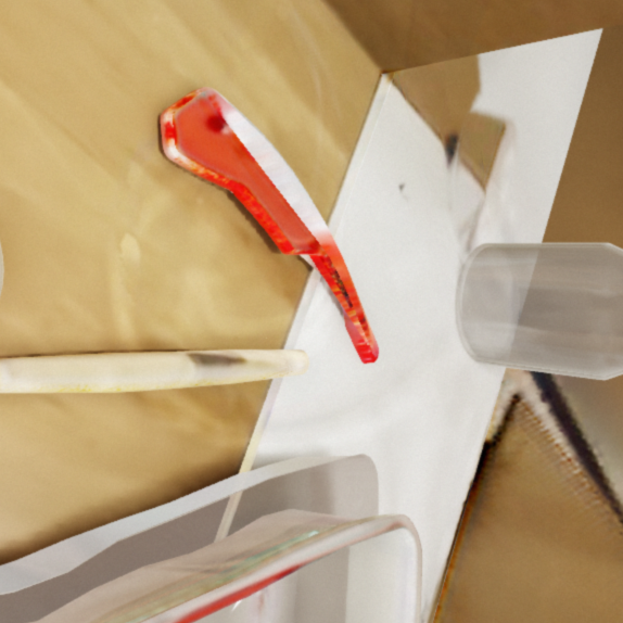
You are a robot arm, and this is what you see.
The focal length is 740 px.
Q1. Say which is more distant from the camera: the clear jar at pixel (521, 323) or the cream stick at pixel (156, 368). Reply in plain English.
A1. The clear jar is the farther one.

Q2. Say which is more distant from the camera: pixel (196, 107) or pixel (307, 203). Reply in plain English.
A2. Pixel (307, 203) is the farther one.

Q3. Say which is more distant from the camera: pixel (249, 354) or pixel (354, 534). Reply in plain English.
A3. Pixel (249, 354) is the farther one.

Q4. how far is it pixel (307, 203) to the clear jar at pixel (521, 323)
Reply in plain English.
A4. Estimated: 159 millimeters.

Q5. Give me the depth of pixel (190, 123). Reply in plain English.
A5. 295 millimeters from the camera.

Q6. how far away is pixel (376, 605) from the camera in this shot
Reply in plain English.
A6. Looks like 336 millimeters.

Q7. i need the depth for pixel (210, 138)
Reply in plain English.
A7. Pixel (210, 138) sits about 302 millimeters away.

